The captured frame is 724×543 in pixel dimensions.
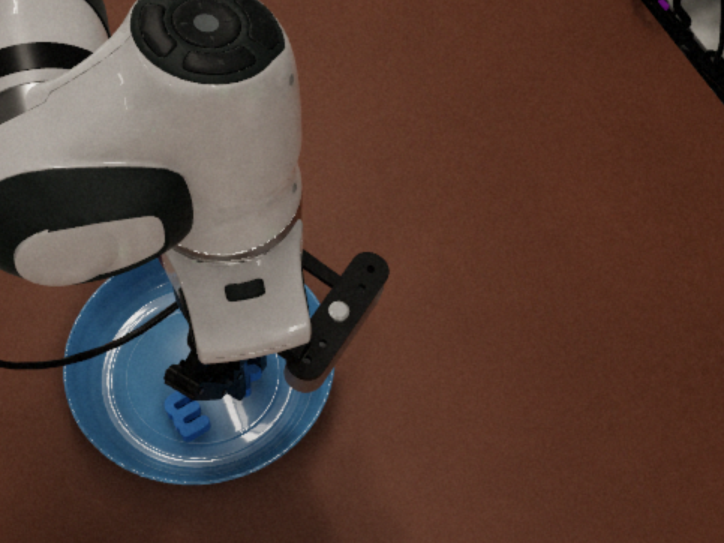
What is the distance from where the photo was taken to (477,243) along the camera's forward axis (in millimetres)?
921

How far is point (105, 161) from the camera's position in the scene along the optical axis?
515 millimetres

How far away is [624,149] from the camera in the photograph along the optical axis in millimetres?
980

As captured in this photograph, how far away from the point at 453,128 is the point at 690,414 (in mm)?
318

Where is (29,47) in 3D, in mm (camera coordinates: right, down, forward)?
(-161, -109, 539)

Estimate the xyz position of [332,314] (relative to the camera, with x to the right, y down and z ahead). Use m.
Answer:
(-0.018, 0.025, 0.653)

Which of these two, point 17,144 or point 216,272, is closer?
point 17,144

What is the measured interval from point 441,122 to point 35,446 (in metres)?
0.440

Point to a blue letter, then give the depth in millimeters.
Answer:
(195, 408), 812 millimeters

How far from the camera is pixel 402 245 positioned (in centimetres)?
91.8

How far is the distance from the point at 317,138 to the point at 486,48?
0.189 meters

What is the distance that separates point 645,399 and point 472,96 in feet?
1.043

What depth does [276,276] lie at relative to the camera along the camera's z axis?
0.611 metres

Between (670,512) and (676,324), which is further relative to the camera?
(676,324)

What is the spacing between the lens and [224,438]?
0.815 m

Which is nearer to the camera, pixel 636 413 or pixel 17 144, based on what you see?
pixel 17 144

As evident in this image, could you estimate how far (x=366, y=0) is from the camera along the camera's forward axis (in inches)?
41.95

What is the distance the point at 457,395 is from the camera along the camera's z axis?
0.847 metres
